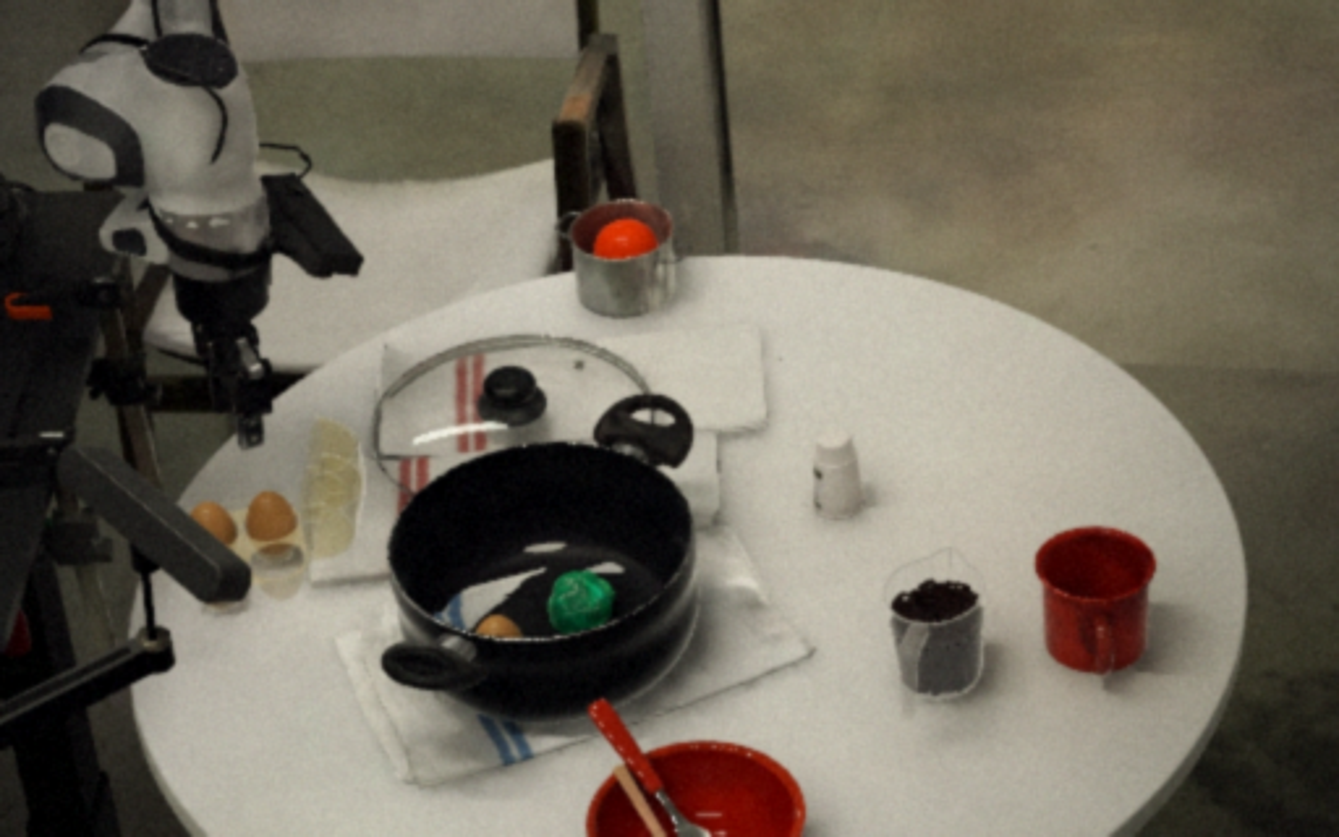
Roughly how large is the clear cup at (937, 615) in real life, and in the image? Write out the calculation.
True size ≈ 11.3 cm
Edge pixels: (928, 554), (951, 697)
Size in pixels = √((951 − 928)² + (697 − 554)²) = 145 px
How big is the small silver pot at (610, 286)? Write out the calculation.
True size ≈ 9.3 cm
Edge pixels: (575, 274), (673, 240)
Size in pixels = √((673 − 575)² + (274 − 240)²) = 104 px
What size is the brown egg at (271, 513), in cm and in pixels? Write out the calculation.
True size ≈ 4.1 cm
Edge pixels: (271, 491), (271, 541)
Size in pixels = 541 − 491 = 50 px
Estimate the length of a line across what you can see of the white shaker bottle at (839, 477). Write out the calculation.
True size ≈ 7.9 cm
Edge pixels: (839, 427), (839, 520)
Size in pixels = 520 − 427 = 93 px
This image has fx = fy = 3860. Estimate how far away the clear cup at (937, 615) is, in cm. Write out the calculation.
Depth = focal length × true size / size in pixels = 3860 × 11.3 / 145 = 300.8 cm
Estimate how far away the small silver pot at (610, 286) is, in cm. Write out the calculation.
Depth = focal length × true size / size in pixels = 3860 × 9.3 / 104 = 345.2 cm
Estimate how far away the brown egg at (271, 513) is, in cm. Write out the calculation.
Depth = focal length × true size / size in pixels = 3860 × 4.1 / 50 = 316.5 cm
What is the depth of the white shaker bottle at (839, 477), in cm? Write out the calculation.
Depth = focal length × true size / size in pixels = 3860 × 7.9 / 93 = 327.9 cm
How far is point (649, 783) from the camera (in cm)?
286.5
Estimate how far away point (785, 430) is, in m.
3.274
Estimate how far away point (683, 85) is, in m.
4.288
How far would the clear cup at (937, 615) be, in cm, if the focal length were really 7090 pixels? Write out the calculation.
Depth = focal length × true size / size in pixels = 7090 × 11.3 / 145 = 552.5 cm
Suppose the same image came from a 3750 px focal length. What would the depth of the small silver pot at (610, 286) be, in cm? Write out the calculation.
Depth = focal length × true size / size in pixels = 3750 × 9.3 / 104 = 335.3 cm
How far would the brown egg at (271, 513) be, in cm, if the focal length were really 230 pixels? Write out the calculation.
Depth = focal length × true size / size in pixels = 230 × 4.1 / 50 = 18.9 cm
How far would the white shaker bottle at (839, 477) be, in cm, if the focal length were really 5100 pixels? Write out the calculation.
Depth = focal length × true size / size in pixels = 5100 × 7.9 / 93 = 433.2 cm
